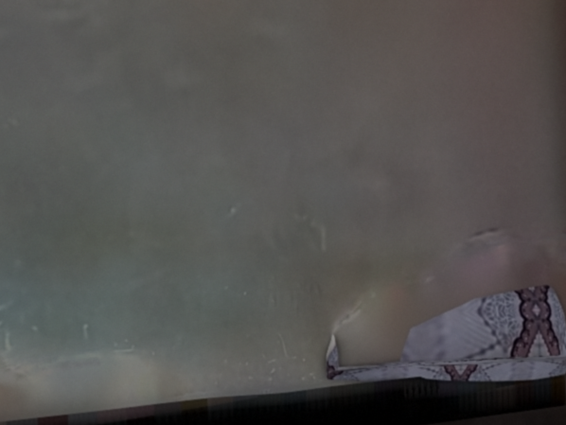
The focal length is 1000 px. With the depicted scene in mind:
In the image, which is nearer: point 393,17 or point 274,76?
point 274,76

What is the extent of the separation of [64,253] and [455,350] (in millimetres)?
908

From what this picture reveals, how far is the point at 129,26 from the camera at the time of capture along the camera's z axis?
1917mm

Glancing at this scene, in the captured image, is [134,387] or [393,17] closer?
[134,387]

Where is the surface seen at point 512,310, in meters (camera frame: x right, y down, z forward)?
(0.534, 0.229, 2.303)

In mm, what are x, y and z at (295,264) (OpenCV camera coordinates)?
(27, 108, 2064)

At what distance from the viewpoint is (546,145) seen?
237.6 cm

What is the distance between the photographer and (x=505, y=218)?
7.596ft

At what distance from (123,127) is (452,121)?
30.25 inches

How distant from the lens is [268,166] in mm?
2041

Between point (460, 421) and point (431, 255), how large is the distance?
15.27 inches

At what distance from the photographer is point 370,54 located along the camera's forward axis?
2.156m

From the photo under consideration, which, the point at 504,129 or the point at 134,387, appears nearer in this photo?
the point at 134,387

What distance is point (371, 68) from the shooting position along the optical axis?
2.157m

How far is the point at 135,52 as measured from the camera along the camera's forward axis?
192.1 cm

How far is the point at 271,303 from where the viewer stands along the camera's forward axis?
203.7 cm

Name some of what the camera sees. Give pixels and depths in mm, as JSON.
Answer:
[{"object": "pale patterned fabric", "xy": [449, 345], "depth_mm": 2225}]

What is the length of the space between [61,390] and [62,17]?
2.251 ft
